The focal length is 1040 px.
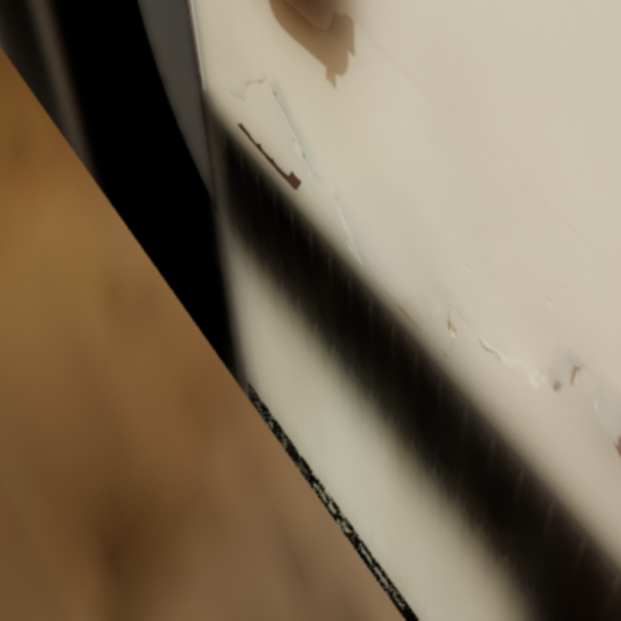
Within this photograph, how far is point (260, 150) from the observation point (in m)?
1.429

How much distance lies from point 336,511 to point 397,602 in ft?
0.641

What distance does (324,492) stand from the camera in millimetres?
1877

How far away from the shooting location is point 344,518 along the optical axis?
1.828 m

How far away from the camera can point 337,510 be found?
6.054ft

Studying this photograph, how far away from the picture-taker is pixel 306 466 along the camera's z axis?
6.271 feet

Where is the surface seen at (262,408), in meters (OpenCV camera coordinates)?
(-0.092, 0.189, 2.018)

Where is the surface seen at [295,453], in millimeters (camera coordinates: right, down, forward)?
(-28, 264, 1940)

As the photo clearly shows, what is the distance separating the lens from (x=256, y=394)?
2.021 meters

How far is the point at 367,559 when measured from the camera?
1.805 metres

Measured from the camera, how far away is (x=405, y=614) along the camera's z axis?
174.1 centimetres

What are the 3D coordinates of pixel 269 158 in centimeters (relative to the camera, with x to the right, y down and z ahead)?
(-5.6, -20.7, 141.4)

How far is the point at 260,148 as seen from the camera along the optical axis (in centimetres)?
142.9
